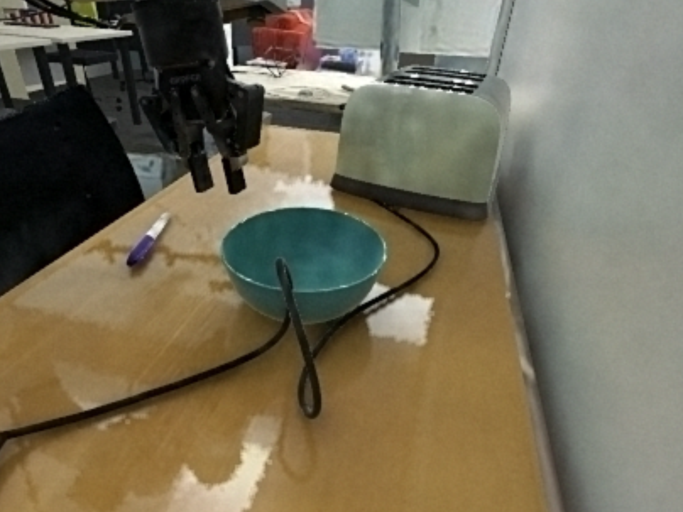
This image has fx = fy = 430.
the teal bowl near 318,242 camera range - 0.524 m
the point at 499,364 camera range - 0.411 m
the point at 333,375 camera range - 0.382 m
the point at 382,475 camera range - 0.306 m
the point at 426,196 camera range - 0.675 m
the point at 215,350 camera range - 0.396 m
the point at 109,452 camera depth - 0.302 m
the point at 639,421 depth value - 0.284 m
